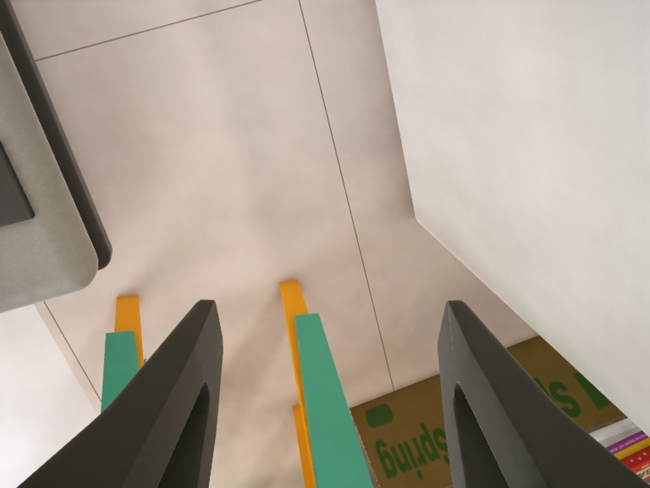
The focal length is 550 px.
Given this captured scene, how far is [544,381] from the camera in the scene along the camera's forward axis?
1258 millimetres

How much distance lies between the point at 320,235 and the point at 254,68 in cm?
34.2

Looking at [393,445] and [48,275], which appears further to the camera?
[393,445]

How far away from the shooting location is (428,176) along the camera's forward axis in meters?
0.938

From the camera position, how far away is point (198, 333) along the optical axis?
0.296 feet

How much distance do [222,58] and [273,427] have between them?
31.78 inches

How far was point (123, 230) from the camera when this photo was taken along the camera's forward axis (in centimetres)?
99.0

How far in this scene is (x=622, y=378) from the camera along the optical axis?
1.862ft

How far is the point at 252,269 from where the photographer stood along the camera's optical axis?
42.71 inches

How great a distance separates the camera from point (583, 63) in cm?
46.8

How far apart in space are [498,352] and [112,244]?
1000mm

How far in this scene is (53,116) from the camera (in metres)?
0.801

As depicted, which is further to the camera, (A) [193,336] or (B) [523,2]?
(B) [523,2]

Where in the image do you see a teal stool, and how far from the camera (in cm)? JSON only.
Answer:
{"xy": [322, 382], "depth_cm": 82.9}

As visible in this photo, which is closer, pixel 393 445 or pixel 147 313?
pixel 147 313

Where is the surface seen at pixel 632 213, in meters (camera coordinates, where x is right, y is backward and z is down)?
(0.263, -0.470, -0.026)

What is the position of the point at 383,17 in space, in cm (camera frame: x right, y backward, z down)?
(9.6, -89.5, -36.9)
